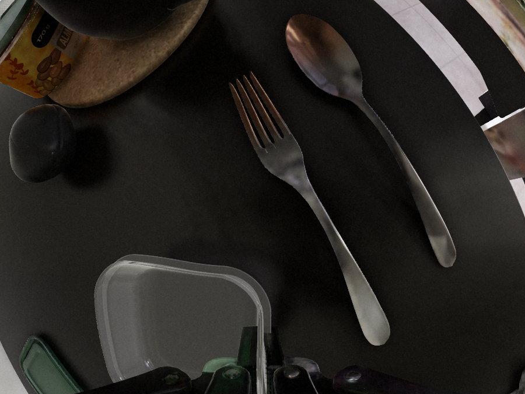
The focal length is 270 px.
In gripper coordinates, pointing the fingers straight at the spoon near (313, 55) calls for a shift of 32 millimeters right and 153 millimeters up.
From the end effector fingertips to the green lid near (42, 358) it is 216 millimeters.
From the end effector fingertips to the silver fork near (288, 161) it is 93 millimeters.
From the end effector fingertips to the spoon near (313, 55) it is 157 millimeters.
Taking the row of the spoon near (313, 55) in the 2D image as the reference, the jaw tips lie below it.
